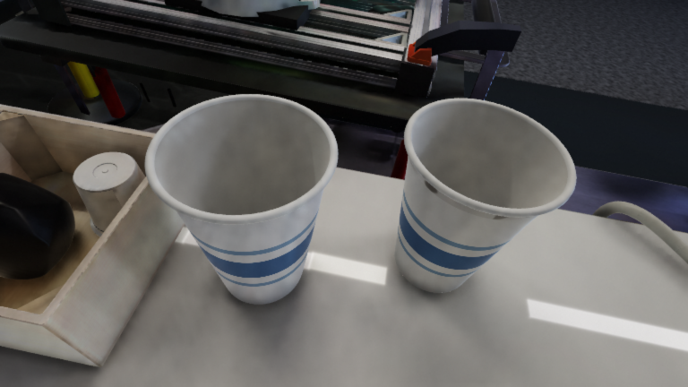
Work out how much farther the spot at pixel (395, 114) lies from the camera than the white cable at (682, 246) does. Measure in centimetres.
11.7 centimeters

What is the distance between the camera and the spot at pixel (156, 220)? Measure in centimetres.
23.6 centimeters

Tell me the distance from the viewpoint to the spot at pixel (38, 221). Measure in centimetres.
21.5 centimeters

What distance separates the spot at pixel (135, 37) from the camera? Measure in centimetres.
46.4 centimeters

